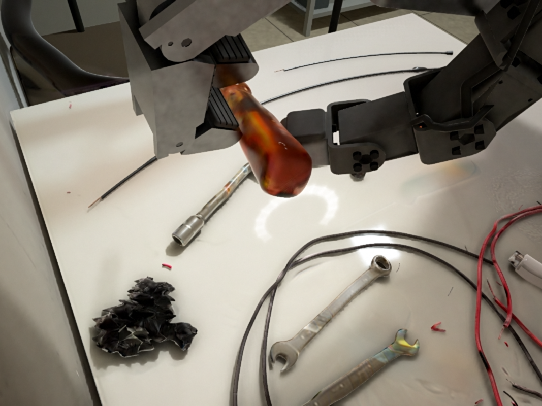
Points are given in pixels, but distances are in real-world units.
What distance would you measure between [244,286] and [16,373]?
195 mm

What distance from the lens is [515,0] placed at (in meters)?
0.136

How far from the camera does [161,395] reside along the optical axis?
27.4 cm

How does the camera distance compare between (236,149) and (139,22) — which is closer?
(139,22)

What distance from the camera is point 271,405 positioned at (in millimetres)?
270

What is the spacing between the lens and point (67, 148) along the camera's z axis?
1.385ft

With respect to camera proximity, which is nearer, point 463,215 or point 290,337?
point 290,337

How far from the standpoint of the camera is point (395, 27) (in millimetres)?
665

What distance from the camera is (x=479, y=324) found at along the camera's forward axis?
0.330 m

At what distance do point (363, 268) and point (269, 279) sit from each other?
87 mm

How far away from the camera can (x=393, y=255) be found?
1.204 feet

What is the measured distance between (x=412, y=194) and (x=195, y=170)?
0.762ft

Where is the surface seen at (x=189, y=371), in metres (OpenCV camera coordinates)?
(-0.060, 0.124, 0.286)

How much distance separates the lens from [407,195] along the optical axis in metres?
0.418

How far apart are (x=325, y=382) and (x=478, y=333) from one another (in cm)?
13.3

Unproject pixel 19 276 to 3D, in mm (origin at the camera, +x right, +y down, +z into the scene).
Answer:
(-144, 42, 219)

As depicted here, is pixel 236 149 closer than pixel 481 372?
No
